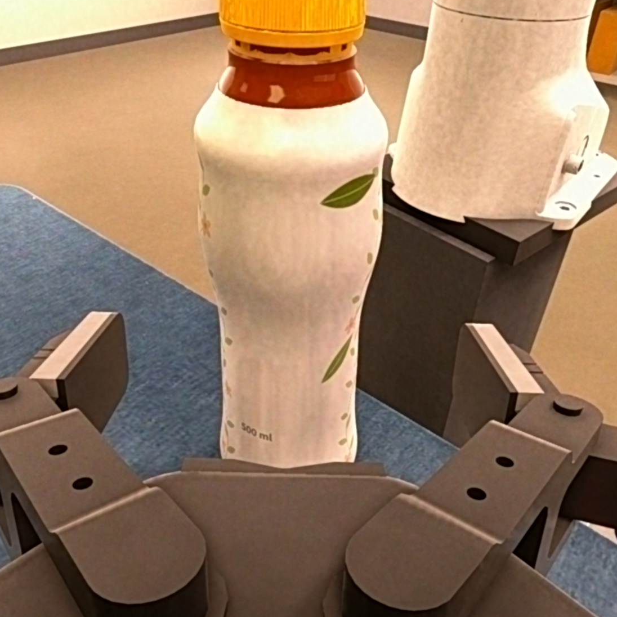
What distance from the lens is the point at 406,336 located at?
53.2 cm

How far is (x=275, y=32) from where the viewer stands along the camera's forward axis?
142 mm

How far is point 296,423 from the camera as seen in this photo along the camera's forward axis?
21.7 cm

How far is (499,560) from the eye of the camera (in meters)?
0.066

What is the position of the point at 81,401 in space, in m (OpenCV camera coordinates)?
(-0.047, 0.019, 0.117)

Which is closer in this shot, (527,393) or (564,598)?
(564,598)

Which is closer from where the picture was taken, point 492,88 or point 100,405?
point 100,405

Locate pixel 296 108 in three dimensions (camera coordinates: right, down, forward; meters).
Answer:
(-0.003, -0.053, 0.151)

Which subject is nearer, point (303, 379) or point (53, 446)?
point (53, 446)

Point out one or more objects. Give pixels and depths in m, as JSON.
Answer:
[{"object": "white bottle", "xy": [284, 209], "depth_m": 0.161}]

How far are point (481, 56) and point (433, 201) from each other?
0.108 metres

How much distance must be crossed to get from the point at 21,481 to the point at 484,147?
408 mm

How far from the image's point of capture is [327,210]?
163 millimetres

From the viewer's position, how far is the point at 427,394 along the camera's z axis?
54.1 centimetres

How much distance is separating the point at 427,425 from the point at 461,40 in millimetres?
342

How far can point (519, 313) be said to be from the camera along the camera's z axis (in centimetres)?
52.7

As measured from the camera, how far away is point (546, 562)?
9.3 centimetres
